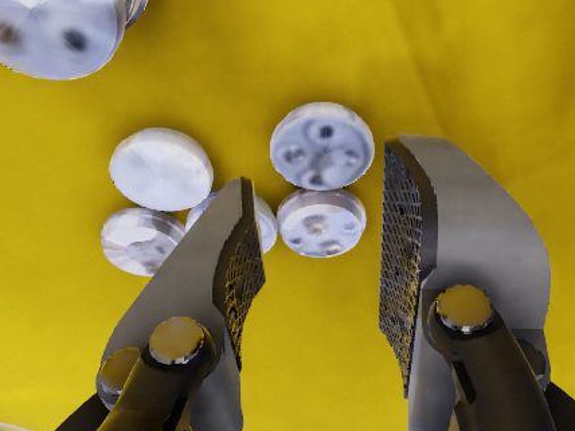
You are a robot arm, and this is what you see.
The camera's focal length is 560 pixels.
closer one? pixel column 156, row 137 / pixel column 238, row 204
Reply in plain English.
Looks like pixel column 238, row 204.
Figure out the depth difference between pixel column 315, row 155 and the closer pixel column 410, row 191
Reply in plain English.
Pixel column 315, row 155 is 45 mm farther back.
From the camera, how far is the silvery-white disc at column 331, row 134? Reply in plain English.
The silvery-white disc at column 331, row 134 sits about 132 mm away.
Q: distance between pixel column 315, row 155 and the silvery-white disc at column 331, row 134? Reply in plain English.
Estimated: 7 mm.
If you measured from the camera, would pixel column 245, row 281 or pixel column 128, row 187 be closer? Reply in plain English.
The nearer one is pixel column 245, row 281.
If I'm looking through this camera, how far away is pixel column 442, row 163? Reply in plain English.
Estimated at 91 mm.
